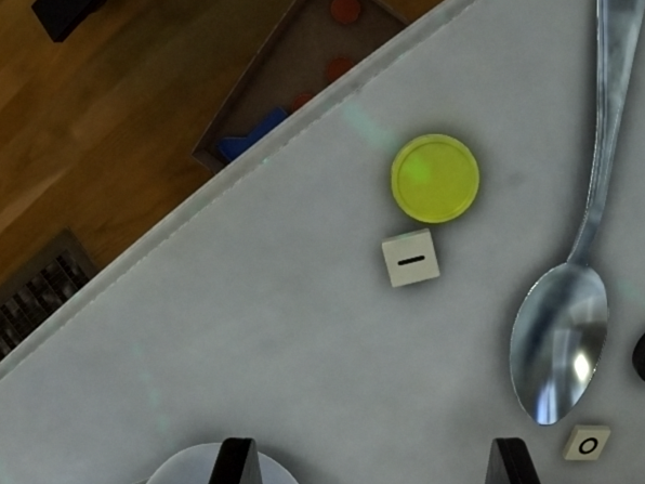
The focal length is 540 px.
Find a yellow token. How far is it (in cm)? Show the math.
Location: (420, 175)
Endpoints: (390, 178), (479, 178)
Span in pixels = 479 - 390 = 89 px
True span ≈ 3.3 cm
Distance from the camera = focal length * true span / span in pixels = 540 * 3.3 / 89 = 20.0 cm
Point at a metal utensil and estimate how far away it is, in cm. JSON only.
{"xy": [551, 332], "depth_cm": 21.2}
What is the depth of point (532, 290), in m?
0.203
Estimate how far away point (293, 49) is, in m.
0.599
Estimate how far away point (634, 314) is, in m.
0.215
